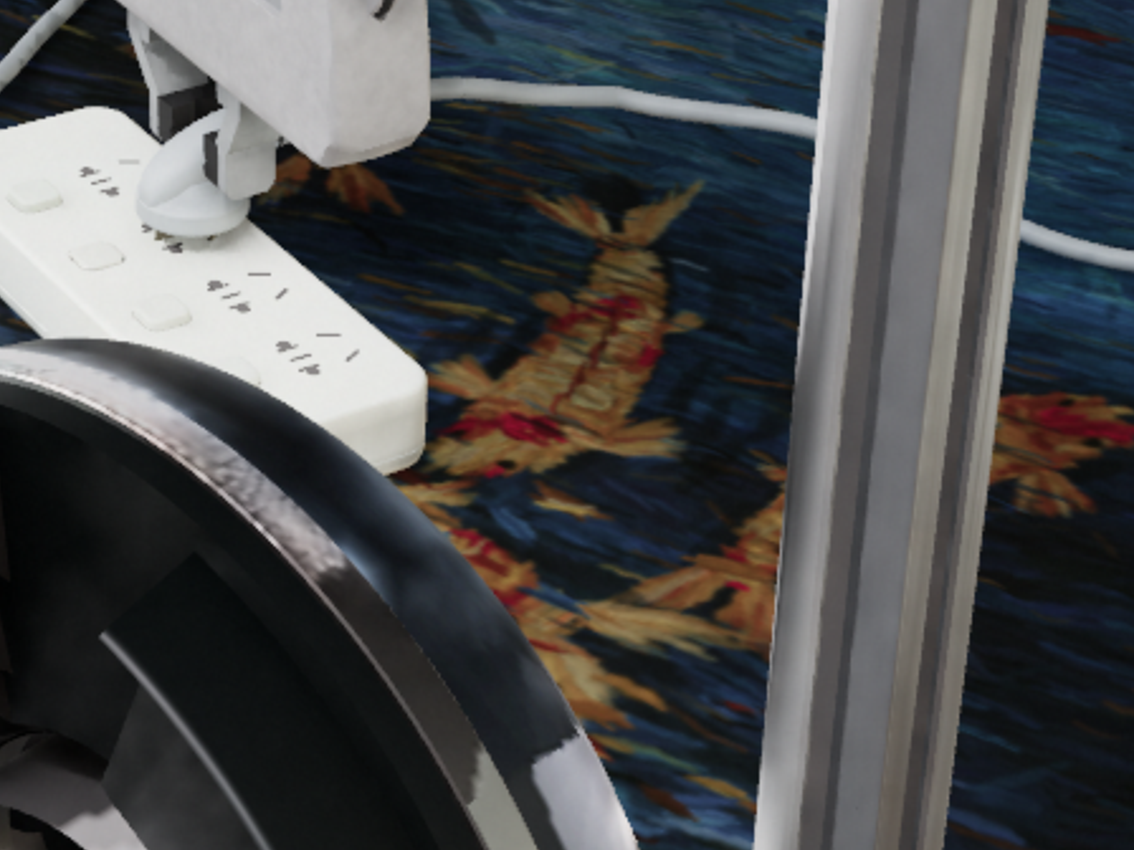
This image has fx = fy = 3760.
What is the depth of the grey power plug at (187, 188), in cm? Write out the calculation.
True size ≈ 3.3 cm
Endpoints: (173, 137), (201, 237)
Size in pixels = sqrt((201 - 173)^2 + (237 - 137)^2) = 104 px
Depth = focal length * true size / size in pixels = 3760 * 3.3 / 104 = 119.3 cm
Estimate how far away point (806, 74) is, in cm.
135.4
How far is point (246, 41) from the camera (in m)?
1.104
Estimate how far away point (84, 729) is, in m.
0.709
